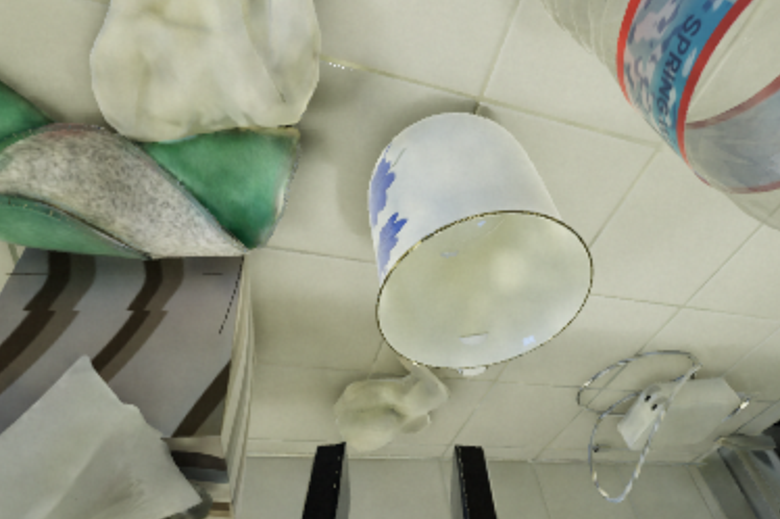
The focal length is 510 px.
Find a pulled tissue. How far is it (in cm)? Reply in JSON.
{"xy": [74, 440], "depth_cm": 16.7}
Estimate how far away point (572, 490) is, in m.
0.558
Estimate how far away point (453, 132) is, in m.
0.219
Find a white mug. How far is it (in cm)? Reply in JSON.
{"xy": [461, 207], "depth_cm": 18.6}
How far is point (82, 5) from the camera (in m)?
0.200
